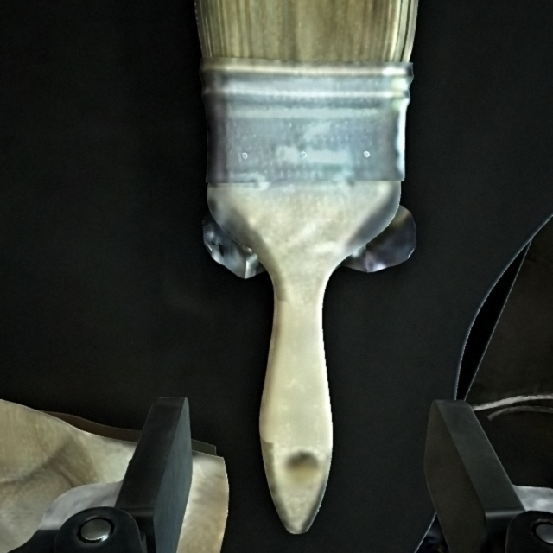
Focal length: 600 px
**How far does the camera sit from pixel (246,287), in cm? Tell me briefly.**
The z-distance from the camera to pixel (246,287) is 19.3 cm.

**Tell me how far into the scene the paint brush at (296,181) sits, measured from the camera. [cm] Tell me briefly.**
The paint brush at (296,181) has a depth from the camera of 17.0 cm.

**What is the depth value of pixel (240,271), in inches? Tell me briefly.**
Pixel (240,271) lies at roughly 7.1 in from the camera.

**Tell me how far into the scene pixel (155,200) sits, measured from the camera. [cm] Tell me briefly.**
Pixel (155,200) appears at a camera distance of 18.4 cm.

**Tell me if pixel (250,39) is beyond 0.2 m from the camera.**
no

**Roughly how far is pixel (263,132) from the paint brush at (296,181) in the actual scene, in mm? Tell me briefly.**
The segment joining pixel (263,132) and the paint brush at (296,181) has a length of 17 mm.

